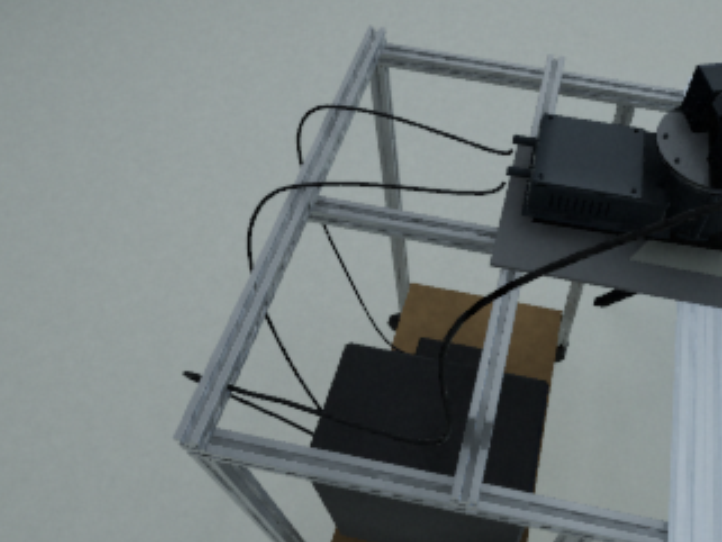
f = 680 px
<question>Distance from camera: which is greater, the spot at pixel [599, 208] or the spot at pixel [387, 457]?
A) the spot at pixel [387, 457]
B) the spot at pixel [599, 208]</question>
<answer>A</answer>
<question>Need the camera-distance difference: the spot at pixel [518, 446] minus the spot at pixel [570, 529].
A) 260 mm
B) 504 mm</question>
<answer>A</answer>
<question>how far away is the spot at pixel [570, 529] from the spot at pixel [599, 208]
A) 154 mm
B) 261 mm
C) 442 mm</question>
<answer>B</answer>
<question>Depth reading at the spot at pixel [534, 82]?
A) 752 mm
B) 532 mm</question>
<answer>A</answer>
<question>what is distance between the spot at pixel [534, 82] and the spot at pixel [228, 340]
A) 440 mm
B) 262 mm</question>
<answer>A</answer>
<question>please estimate depth for the spot at pixel [466, 374]
A) 797 mm
B) 1604 mm</question>
<answer>A</answer>
<question>Distance of the spot at pixel [228, 340] from the lens?
A) 258 mm
B) 389 mm
C) 884 mm
D) 586 mm</question>
<answer>D</answer>
<question>Measure how far the spot at pixel [387, 457] and the spot at pixel [466, 374] are from each other.
A) 131 mm
B) 23 mm
C) 41 mm
D) 73 mm</question>
<answer>A</answer>
